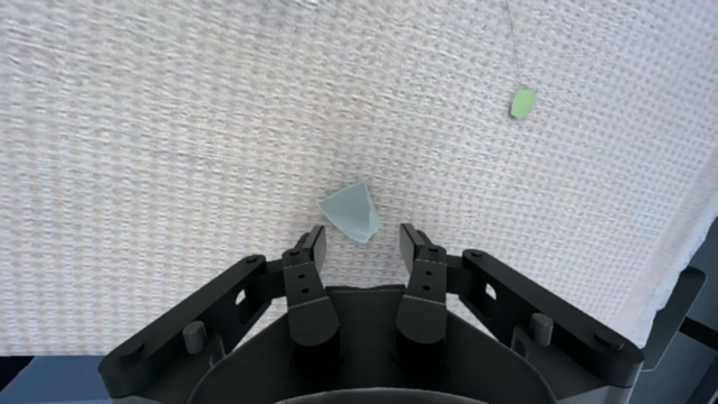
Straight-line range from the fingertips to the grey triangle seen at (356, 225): 2.3 centimetres.
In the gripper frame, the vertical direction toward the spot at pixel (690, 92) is up.
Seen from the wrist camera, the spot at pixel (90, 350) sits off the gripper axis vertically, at 10.5 centimetres down.
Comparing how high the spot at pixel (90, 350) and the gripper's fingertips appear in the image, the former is lower.
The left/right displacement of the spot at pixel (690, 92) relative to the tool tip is 34.0 centimetres to the right.
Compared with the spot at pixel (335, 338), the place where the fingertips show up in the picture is higher.
